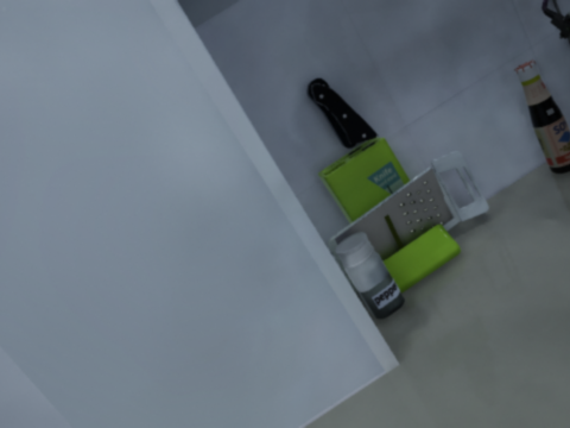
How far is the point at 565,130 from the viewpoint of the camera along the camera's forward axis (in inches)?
30.20

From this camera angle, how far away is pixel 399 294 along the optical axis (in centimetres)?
70.9

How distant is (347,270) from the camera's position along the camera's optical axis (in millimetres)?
701

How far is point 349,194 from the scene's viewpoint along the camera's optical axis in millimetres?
749

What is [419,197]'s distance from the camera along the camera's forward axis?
755 mm

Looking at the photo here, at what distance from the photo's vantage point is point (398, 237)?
763 mm

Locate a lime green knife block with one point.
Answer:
(350,176)

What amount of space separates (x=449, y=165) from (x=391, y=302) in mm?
231

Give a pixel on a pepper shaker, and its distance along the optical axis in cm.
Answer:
(368,287), 68.9 cm

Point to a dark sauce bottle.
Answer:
(567, 161)

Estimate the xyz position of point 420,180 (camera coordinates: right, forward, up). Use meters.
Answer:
(0.213, 0.746, 0.052)

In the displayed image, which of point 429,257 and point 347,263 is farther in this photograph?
point 429,257

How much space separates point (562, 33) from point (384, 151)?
11.58 inches

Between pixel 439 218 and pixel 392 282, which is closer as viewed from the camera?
pixel 392 282

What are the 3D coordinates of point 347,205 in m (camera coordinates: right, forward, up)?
(0.099, 0.750, 0.014)

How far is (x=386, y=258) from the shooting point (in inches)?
30.47

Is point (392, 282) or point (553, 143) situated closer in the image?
point (392, 282)

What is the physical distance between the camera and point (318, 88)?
714 mm

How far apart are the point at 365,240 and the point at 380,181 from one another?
12.2 centimetres

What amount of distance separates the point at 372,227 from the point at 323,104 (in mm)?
204

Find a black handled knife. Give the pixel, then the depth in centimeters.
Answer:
(355, 134), 73.8 centimeters
